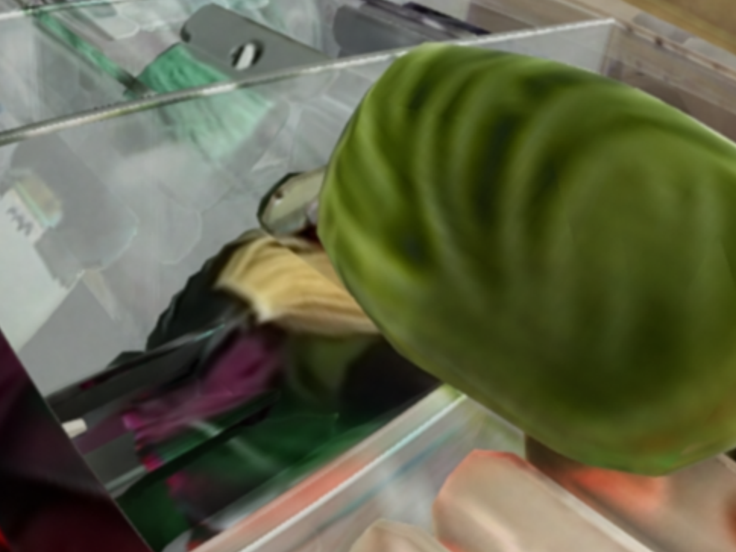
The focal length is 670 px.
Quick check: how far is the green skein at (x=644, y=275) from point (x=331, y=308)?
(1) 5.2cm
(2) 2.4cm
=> 1
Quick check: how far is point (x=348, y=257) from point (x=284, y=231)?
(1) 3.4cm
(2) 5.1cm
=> 2
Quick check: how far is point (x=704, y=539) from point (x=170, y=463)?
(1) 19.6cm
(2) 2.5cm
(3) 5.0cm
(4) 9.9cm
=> 3
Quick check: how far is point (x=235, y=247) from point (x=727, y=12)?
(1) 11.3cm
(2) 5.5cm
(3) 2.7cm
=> 1
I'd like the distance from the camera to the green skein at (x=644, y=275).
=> 2.1cm.
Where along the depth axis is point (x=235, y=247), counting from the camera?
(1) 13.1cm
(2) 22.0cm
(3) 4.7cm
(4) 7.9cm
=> 4
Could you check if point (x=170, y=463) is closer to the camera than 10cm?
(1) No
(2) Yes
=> 2
